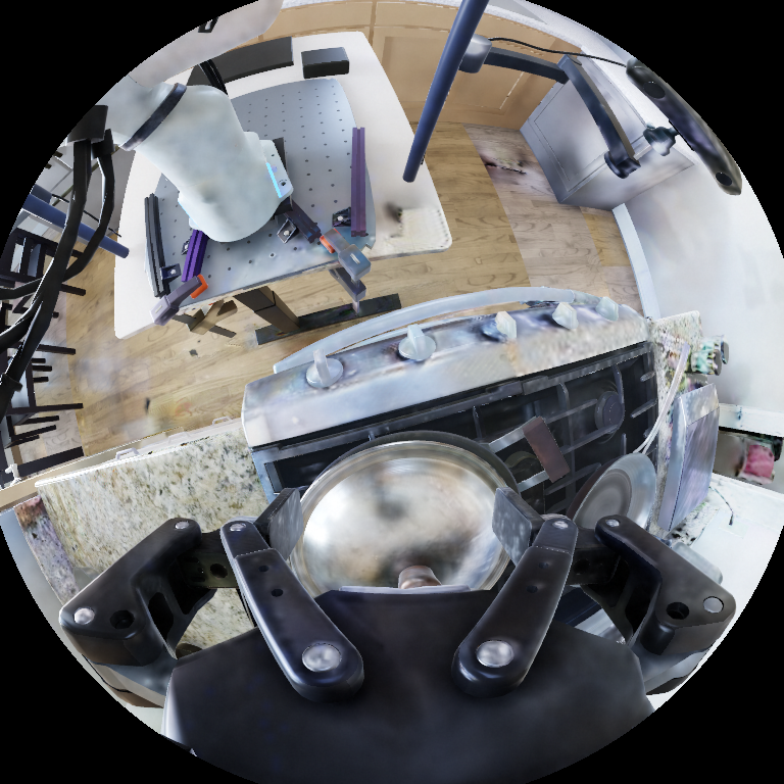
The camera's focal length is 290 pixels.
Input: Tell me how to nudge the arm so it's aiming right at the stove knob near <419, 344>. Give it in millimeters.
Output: Shift 30 millimeters right and 99 millimeters up.
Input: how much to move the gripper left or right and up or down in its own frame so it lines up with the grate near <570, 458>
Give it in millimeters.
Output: It's 282 millimeters right and 69 millimeters down.
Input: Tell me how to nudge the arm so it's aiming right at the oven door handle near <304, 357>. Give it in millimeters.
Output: Shift 137 millimeters left and 89 millimeters up.
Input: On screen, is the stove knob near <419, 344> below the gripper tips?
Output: No.
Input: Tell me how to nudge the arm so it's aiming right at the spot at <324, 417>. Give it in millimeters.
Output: Shift 87 millimeters left and 10 millimeters up.
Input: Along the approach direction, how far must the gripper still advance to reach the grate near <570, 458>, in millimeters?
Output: 255 millimeters ahead.
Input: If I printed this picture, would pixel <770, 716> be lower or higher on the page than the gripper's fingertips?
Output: In the picture, pixel <770, 716> appears lower than the gripper's fingertips.
